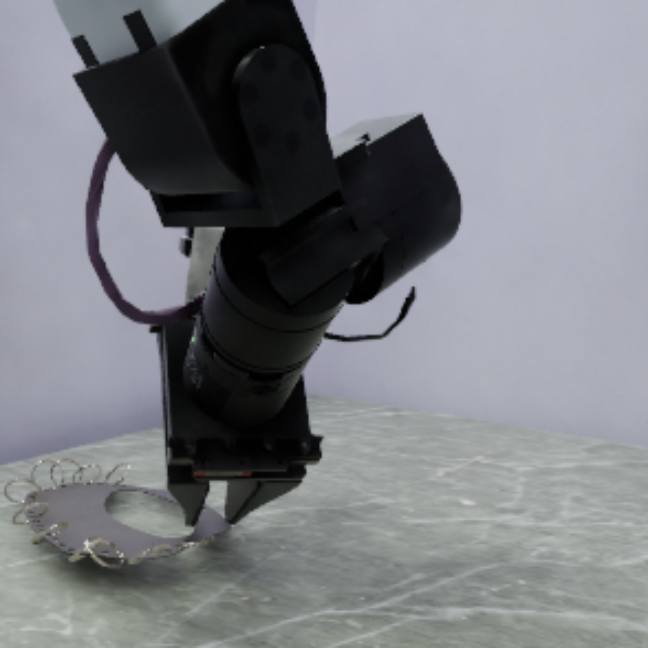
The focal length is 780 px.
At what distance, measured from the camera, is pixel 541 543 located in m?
0.50

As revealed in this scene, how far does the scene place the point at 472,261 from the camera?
0.86 meters

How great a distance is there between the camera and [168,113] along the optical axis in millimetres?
285

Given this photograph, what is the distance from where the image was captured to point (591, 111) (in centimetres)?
80.0

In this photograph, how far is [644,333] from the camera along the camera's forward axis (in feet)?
2.55

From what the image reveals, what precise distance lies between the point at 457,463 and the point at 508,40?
42.1 cm

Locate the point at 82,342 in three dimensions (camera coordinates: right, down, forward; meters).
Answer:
(-0.222, 0.018, 0.704)

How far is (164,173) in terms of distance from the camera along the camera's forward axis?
0.31 metres

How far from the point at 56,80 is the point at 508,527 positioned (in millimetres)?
496

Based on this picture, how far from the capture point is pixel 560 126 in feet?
2.67

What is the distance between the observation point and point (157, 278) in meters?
0.78

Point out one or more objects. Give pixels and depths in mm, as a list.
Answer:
- keyring plate (87,532): 423 mm

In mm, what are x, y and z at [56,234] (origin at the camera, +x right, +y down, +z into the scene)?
(-231, -74, 672)
